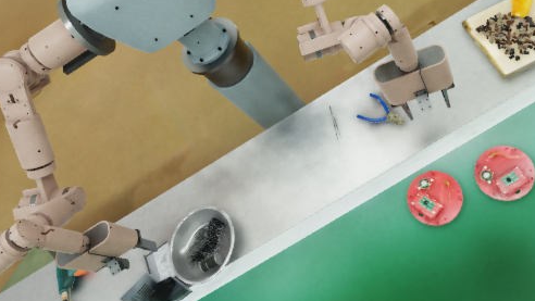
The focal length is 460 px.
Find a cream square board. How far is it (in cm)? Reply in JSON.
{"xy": [505, 66], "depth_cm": 112.5}
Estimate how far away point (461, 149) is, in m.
1.09
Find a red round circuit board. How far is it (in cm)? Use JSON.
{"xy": [494, 164], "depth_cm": 104.5}
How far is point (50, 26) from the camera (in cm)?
108.4
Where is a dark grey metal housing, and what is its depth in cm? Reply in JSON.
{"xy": [147, 296], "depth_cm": 119.7}
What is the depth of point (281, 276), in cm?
111.4
